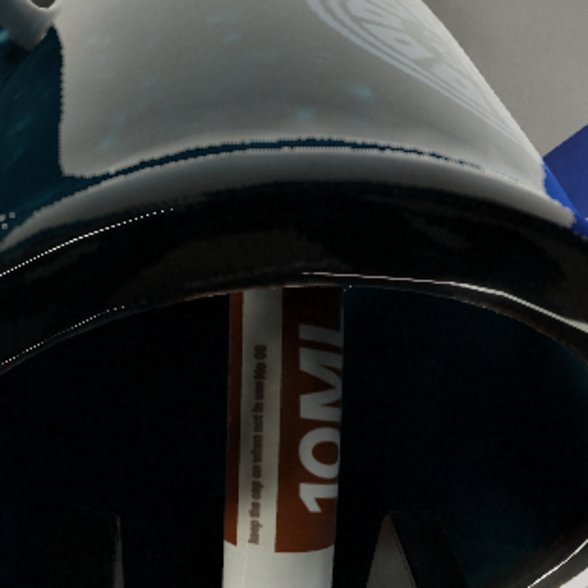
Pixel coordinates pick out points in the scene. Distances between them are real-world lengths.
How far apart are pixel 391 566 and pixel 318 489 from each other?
0.018 metres

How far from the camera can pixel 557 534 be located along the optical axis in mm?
94

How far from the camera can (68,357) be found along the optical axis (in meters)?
0.133

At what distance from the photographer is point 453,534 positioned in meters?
0.114

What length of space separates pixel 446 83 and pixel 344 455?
0.081 m

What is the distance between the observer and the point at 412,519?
8.8 centimetres

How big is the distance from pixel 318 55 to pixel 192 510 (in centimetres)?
9.0

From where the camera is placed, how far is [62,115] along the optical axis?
0.071m

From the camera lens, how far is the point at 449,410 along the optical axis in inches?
5.00

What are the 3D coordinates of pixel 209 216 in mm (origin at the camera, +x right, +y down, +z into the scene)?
(-6, -5, 48)

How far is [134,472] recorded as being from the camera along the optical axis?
12.9 cm

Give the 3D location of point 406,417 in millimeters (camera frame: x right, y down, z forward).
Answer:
(22, 23, 135)

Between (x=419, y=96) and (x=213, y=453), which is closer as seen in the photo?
(x=419, y=96)

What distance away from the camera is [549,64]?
14.3cm

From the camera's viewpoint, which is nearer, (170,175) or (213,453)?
(170,175)

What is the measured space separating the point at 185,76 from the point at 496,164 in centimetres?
3.0

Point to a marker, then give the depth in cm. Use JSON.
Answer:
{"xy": [263, 525], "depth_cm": 9.8}
